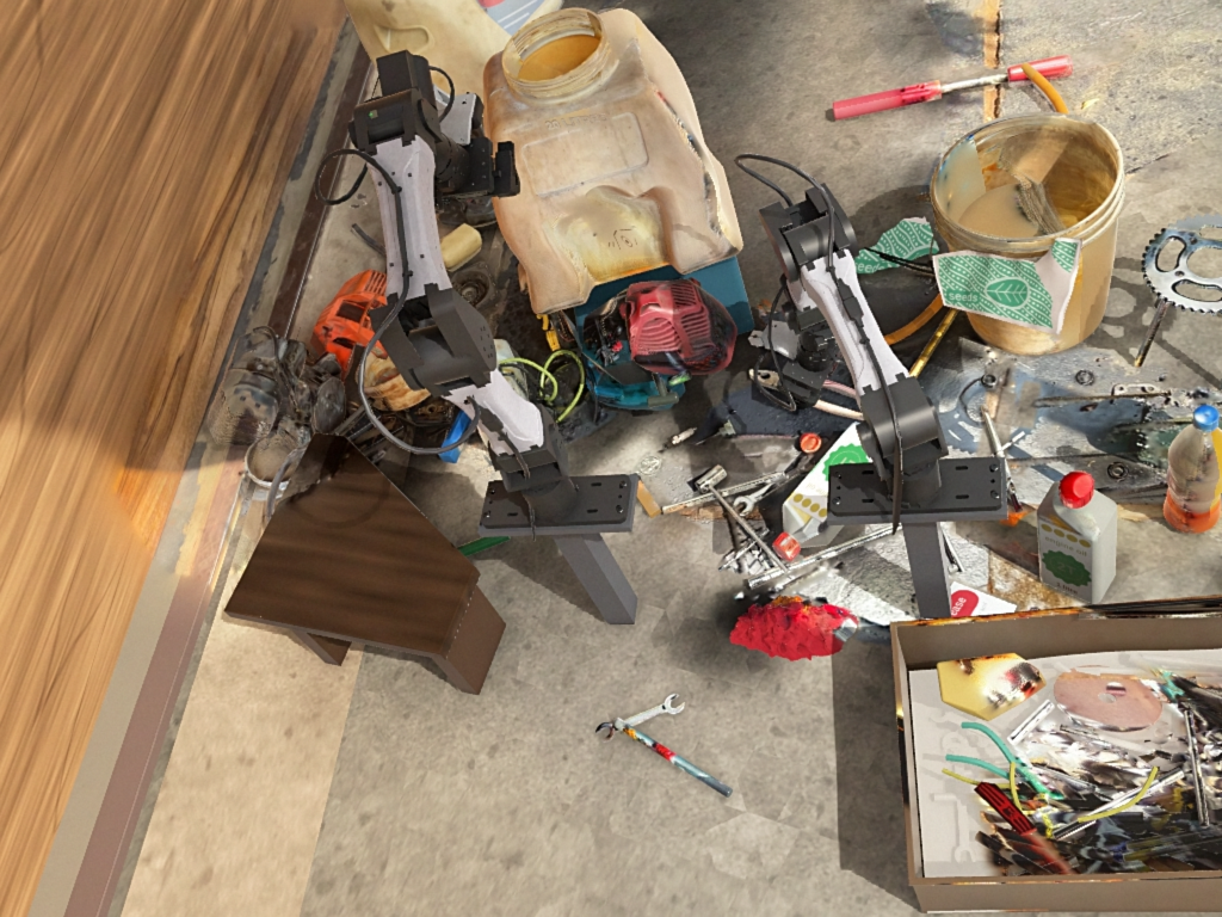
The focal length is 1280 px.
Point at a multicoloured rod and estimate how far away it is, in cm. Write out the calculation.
Location: (677, 761)
Endpoints: (614, 721), (731, 794)
Apparent size = √((731 - 614)² + (794 - 721)²) = 138 px
Actual size ≈ 19.9 cm
Depth = focal length × actual size / apparent size = 1280 × 19.9 / 138 = 184.6 cm
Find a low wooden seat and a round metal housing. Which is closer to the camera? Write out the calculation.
Low wooden seat: pixel (414, 580), depth ≈ 186.6 cm
Round metal housing: pixel (271, 447), depth ≈ 226.5 cm
Compare the depths: 186.6 < 226.5
Closer to the camera: low wooden seat
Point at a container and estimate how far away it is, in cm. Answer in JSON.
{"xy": [585, 81], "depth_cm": 171.6}
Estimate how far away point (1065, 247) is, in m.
1.739
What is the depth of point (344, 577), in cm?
190.5
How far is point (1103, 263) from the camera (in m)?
1.852
